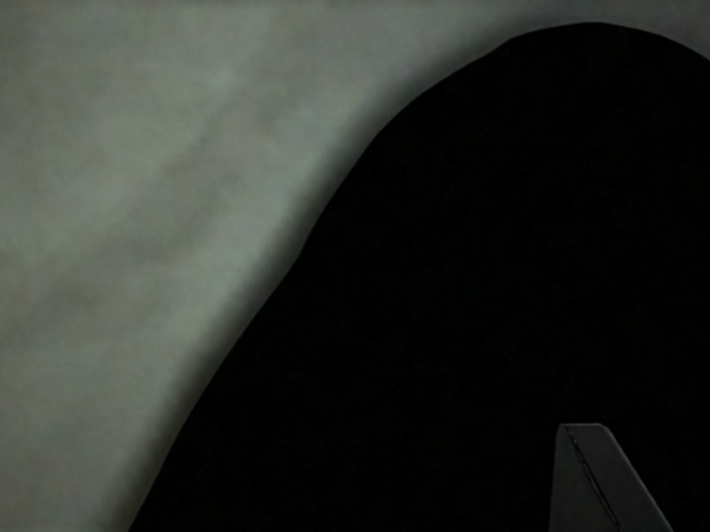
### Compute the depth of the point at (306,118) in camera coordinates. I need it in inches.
~12.3 inches

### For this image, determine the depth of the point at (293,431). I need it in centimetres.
~31.2 centimetres

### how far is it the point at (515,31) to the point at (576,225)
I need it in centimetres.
~7.2 centimetres

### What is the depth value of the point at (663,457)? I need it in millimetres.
~303 millimetres

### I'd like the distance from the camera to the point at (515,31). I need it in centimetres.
~31.7 centimetres

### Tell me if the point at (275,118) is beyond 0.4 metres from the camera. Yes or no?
No

